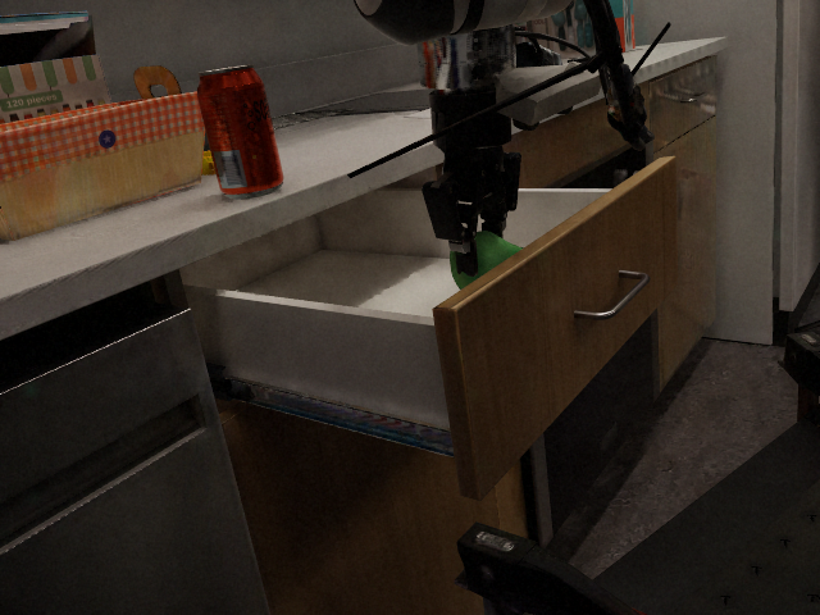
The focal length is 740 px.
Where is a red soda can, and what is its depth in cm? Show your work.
Position in the image: (244, 118)
Edges: (225, 67), (253, 197)
Size in the image = sqrt((253 - 225)**2 + (197 - 67)**2) = 133 px
True size ~ 12.2 cm
Distance from the camera = focal length * true size / size in the image = 740 * 12.2 / 133 = 67.9 cm
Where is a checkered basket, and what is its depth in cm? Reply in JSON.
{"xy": [144, 165], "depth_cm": 77.8}
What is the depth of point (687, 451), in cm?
170.7
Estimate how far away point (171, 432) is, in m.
0.65
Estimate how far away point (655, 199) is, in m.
0.76
